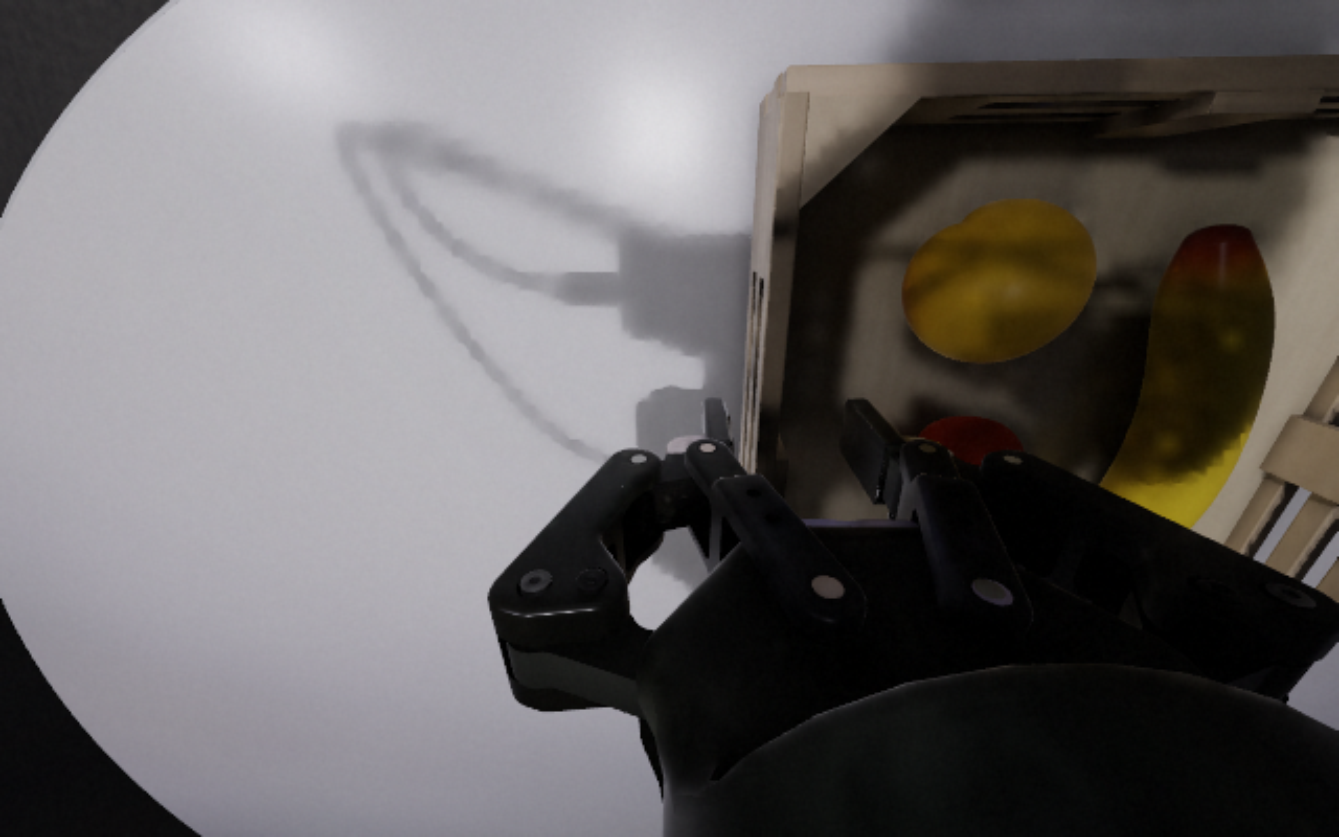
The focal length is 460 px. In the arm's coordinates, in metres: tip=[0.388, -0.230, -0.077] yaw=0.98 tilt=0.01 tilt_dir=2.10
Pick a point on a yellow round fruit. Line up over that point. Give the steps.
Yellow round fruit: at (1034, 258)
Spot straight below the gripper: (775, 407)
Gap right in the picture ≈ 0.080 m
Gap up in the picture ≈ 0.055 m
Picture right, in the arm's axes = (cos(yaw), sin(yaw)) = (cos(0.98), sin(0.98)) = (0.557, 0.830)
Picture up, in the arm's axes = (-sin(yaw), cos(yaw)) = (-0.830, 0.557)
Move = gap right × picture right + gap up × picture up = 0.080 × (0.557, 0.830) + 0.055 × (-0.830, 0.557) = (-0.001, 0.097) m
New position = tip + move = (0.388, -0.230) + (-0.001, 0.097) = (0.387, -0.133) m
Distance to move = √((-0.001)² + 0.097²) = 0.097 m
Lined up before moving (within 0.02 m)? 0.097 ≥ 0.02, so no
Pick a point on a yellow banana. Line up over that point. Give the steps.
Yellow banana: at (1191, 430)
Spot straight below the gripper: (775, 407)
Gap right in the picture ≈ 0.179 m
Gap up in the picture ≈ -0.017 m
Picture right, in the arm's axes = (cos(yaw), sin(yaw)) = (cos(0.98), sin(0.98)) = (0.557, 0.830)
Picture up, in the arm's axes = (-sin(yaw), cos(yaw)) = (-0.830, 0.557)
Move = gap right × picture right + gap up × picture up = 0.179 × (0.557, 0.830) + (-0.017) × (-0.830, 0.557) = (0.114, 0.139) m
New position = tip + move = (0.388, -0.230) + (0.114, 0.139) = (0.502, -0.091) m
Distance to move = √(0.114² + 0.139²) = 0.180 m
Lined up before moving (within 0.02 m)? 0.180 ≥ 0.02, so no
